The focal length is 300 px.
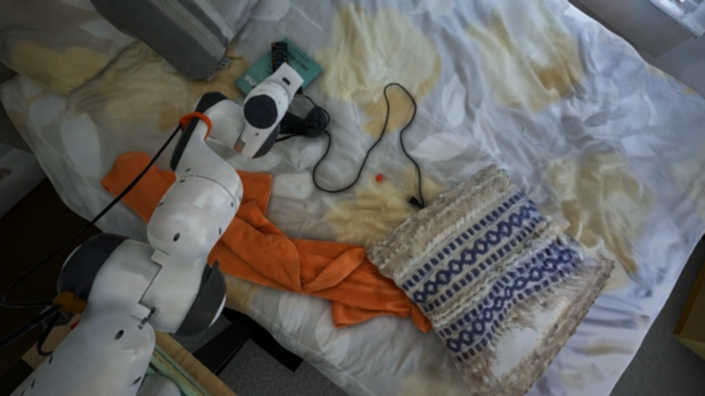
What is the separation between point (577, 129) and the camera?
1005mm

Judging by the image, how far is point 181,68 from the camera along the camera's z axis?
2.865ft

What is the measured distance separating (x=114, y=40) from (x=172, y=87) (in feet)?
0.667

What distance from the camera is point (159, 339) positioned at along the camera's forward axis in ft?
2.458

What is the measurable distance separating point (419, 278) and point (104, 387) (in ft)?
2.070

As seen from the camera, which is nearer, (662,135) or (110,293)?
(110,293)

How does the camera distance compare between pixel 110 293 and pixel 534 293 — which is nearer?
pixel 110 293

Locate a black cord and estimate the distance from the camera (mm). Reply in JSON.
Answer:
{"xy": [414, 200], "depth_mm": 924}

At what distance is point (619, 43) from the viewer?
110.0 cm

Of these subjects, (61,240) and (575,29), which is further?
(61,240)

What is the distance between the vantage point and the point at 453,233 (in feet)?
2.601

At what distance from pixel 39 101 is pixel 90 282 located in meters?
0.859

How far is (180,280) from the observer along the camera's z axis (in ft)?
1.430

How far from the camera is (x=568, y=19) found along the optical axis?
42.52 inches

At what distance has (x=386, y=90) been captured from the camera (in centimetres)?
100.6

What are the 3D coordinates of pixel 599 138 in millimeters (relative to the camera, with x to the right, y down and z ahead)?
(829, -198, 1001)

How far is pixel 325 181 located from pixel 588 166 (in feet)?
2.819

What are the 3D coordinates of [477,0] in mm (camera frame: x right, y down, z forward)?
(450, -711, 1074)
